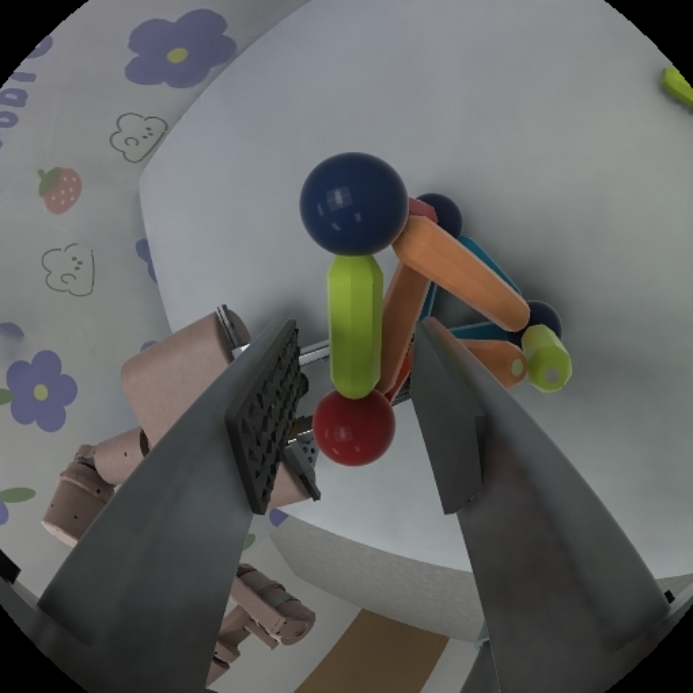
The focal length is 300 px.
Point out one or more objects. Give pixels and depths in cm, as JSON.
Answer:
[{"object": "yellow green stick", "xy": [555, 359], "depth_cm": 8.4}, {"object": "dark blue ball", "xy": [371, 194], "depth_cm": 6.9}, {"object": "orange stick", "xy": [421, 241], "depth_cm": 8.9}, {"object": "red ball", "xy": [347, 439], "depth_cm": 10.1}]

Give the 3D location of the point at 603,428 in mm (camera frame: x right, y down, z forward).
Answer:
(174, 56, 143)

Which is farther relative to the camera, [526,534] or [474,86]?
[474,86]

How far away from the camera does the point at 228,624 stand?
245 mm

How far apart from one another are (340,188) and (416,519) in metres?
0.31

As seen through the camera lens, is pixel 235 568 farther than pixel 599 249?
No

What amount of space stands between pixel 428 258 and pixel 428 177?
0.10 metres

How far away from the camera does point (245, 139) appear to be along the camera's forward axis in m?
0.22

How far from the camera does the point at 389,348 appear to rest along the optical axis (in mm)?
120

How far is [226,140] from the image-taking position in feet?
0.75

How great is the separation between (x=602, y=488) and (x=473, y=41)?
32.4 centimetres

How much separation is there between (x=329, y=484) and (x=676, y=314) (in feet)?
1.20

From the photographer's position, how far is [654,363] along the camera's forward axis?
0.11m

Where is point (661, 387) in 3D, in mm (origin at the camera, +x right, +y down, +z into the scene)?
(200, 26, 111)

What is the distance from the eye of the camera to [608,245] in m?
0.11

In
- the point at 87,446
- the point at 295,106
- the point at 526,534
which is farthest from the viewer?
the point at 87,446

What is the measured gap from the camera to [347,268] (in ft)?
0.28

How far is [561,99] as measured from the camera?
3.65 inches
